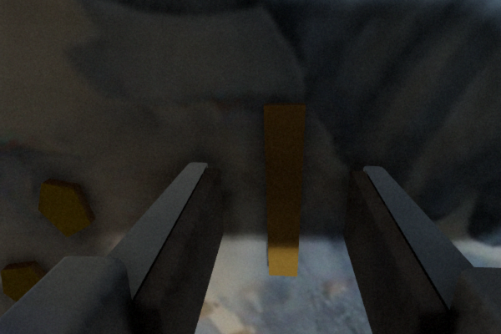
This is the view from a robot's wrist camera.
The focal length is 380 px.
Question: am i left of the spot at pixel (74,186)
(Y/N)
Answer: N.

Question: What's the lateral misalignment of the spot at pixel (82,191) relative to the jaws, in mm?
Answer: Something like 53 millimeters to the left.

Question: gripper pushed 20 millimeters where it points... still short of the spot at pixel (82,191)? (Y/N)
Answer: N.

